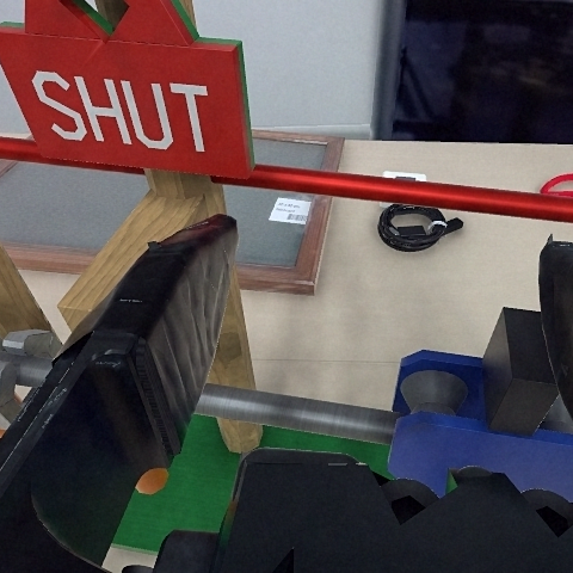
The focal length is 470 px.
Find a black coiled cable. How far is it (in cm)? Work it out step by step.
Position in the image: (412, 238)
Edges: (377, 225), (448, 233)
Apparent size = sqrt((448 - 377)^2 + (233 - 225)^2) = 71 px
Actual size: about 7.0 cm
Depth = focal length * actual size / apparent size = 470 * 7.0 / 71 = 46.3 cm
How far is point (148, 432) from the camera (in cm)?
7.3
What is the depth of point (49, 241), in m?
0.438
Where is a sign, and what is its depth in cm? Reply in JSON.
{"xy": [185, 76], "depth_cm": 12.0}
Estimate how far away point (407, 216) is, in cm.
49.9
